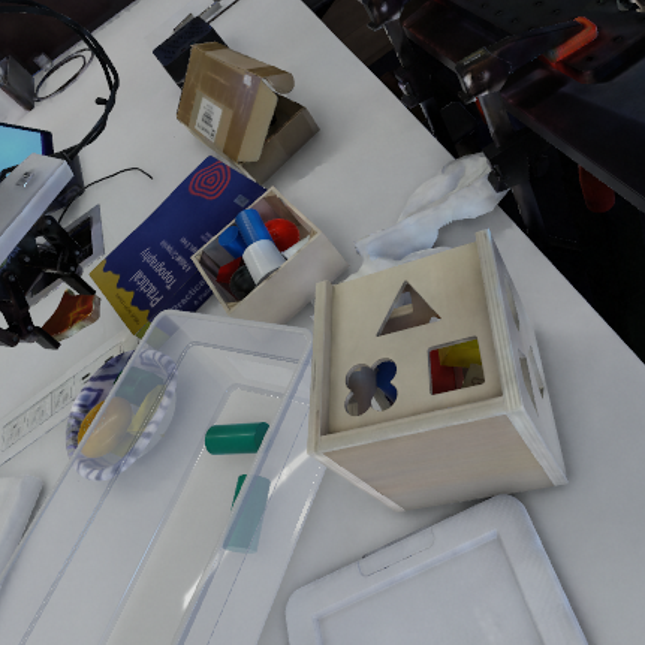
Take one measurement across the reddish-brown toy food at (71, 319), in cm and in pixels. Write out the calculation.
Physical size ≈ 6.0 cm
Edge pixels: (59, 340), (87, 294)
Apparent size = √((87 - 59)² + (340 - 294)²) = 54 px
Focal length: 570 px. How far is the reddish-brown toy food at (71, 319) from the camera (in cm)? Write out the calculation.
Depth = focal length · physical size / apparent size = 570 · 6.0 / 54 = 63.3 cm
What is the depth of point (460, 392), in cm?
35.2
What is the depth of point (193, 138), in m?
1.00
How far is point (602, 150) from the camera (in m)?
0.39
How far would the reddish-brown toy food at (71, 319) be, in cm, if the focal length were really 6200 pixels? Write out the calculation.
Depth = focal length · physical size / apparent size = 6200 · 6.0 / 54 = 688.9 cm
